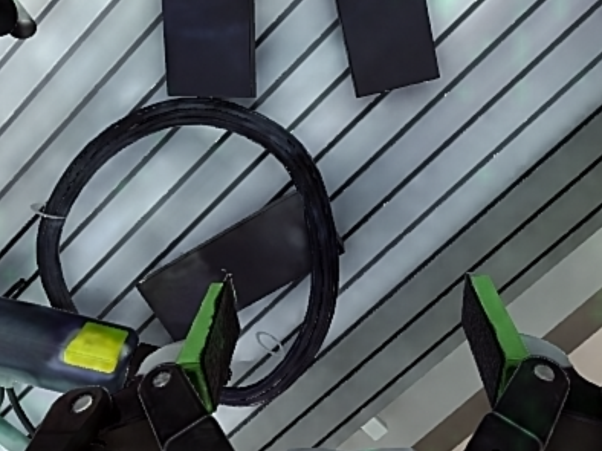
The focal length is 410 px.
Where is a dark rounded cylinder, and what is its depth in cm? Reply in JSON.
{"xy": [89, 356], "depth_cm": 27.5}
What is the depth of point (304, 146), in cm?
30.6
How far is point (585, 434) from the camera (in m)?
0.098
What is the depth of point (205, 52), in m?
0.273
